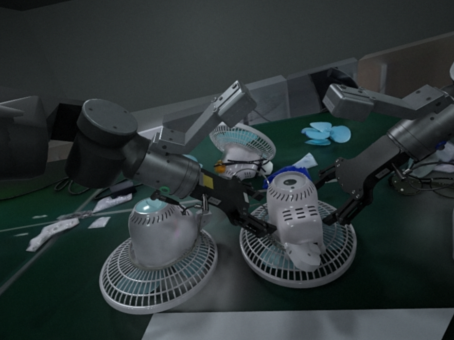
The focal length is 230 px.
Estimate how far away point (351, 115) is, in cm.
26.7
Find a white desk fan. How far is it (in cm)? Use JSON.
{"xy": [295, 193], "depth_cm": 36.6}
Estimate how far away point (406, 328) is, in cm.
29.7
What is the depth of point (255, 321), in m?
0.340
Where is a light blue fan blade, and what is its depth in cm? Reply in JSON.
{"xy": [338, 134], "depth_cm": 83.6}
